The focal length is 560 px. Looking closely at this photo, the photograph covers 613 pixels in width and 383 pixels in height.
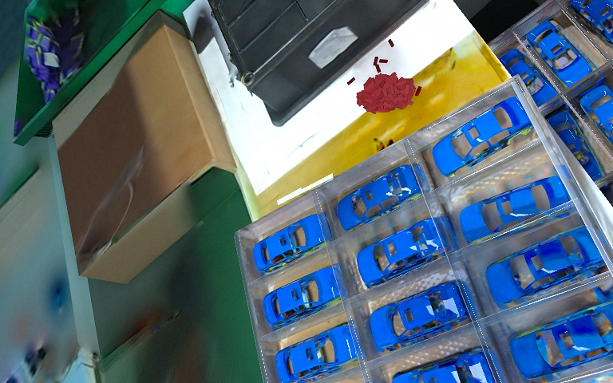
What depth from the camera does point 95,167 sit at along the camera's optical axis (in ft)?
3.548

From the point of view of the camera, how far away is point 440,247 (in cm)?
67.7

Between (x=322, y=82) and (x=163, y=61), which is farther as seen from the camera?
(x=163, y=61)

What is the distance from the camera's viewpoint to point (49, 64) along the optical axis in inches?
54.21

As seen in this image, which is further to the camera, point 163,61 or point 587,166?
point 163,61

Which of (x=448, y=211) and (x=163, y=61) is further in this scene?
(x=163, y=61)

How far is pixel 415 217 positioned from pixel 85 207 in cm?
65.4

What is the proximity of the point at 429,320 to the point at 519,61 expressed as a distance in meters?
0.506

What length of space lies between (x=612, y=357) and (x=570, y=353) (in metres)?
0.047

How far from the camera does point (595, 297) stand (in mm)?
590

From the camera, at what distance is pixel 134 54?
1.107 metres

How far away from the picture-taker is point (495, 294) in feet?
2.078

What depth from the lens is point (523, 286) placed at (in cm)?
63.3

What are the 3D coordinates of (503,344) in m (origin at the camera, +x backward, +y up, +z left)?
(-0.630, -0.172, -0.221)

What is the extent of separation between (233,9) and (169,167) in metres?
0.284

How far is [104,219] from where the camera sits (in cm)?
102.1

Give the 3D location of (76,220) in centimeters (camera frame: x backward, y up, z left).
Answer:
(-107.1, -5.6, 44.1)

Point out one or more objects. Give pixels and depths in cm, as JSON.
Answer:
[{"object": "cardboard box", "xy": [156, 120], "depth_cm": 101.0}]
